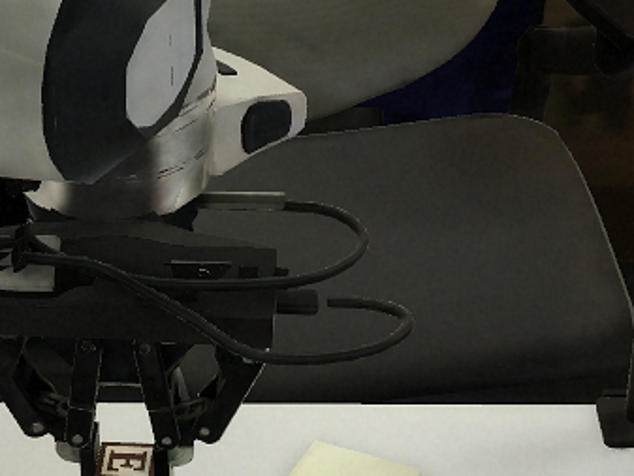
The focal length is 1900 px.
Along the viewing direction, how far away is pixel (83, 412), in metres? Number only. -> 0.87
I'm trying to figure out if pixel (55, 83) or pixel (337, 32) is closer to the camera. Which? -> pixel (55, 83)
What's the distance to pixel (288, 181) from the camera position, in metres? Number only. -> 2.06
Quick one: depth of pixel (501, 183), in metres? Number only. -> 2.04
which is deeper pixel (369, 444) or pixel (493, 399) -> pixel (493, 399)
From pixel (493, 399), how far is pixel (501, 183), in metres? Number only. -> 0.67
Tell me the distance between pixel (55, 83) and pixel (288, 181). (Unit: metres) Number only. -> 1.41
